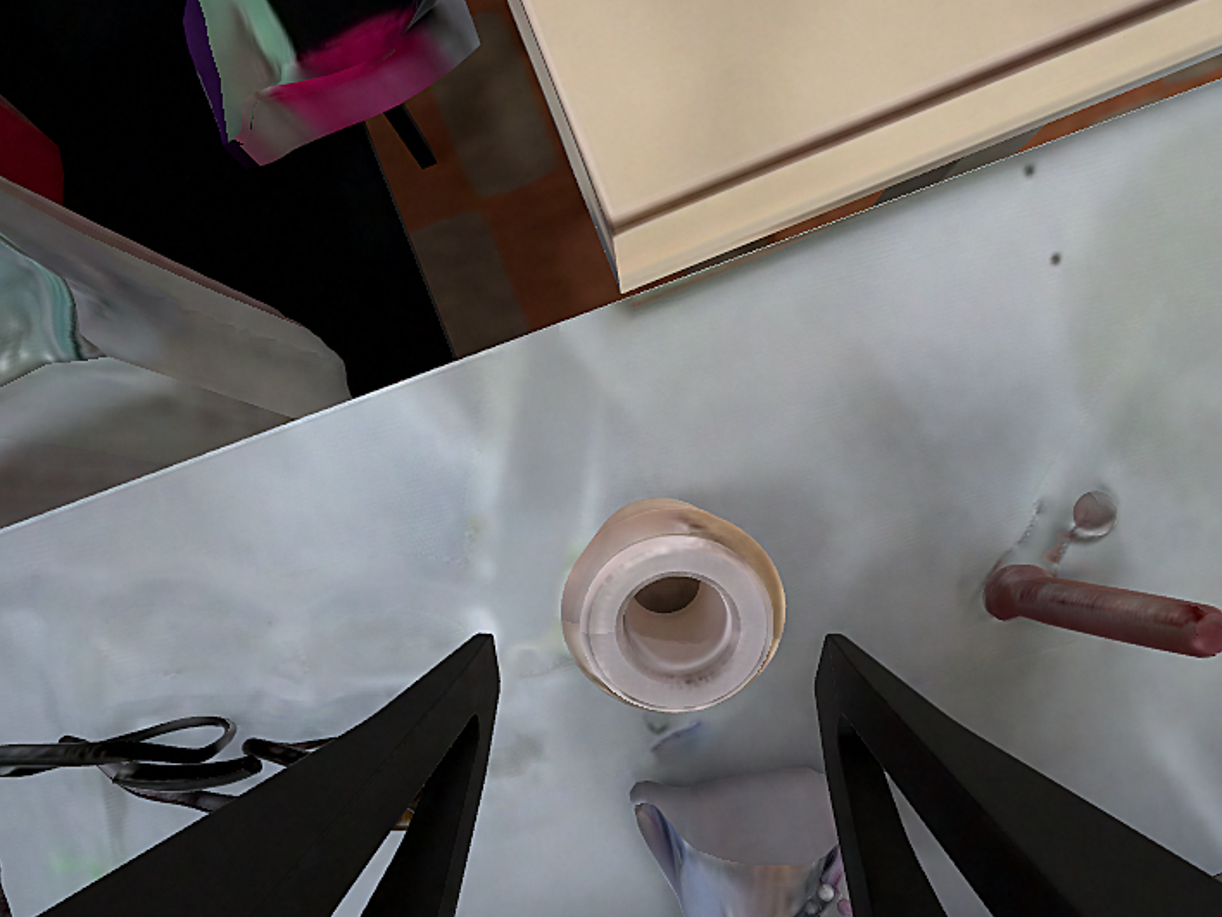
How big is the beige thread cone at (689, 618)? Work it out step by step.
True size ≈ 3.5 cm
Edge pixels: (576, 562), (770, 659)
Size in pixels = sqrt((770 - 576)^2 + (659 - 562)^2) = 217 px
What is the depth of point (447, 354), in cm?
50.4
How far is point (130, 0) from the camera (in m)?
0.480
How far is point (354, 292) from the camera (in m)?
0.498
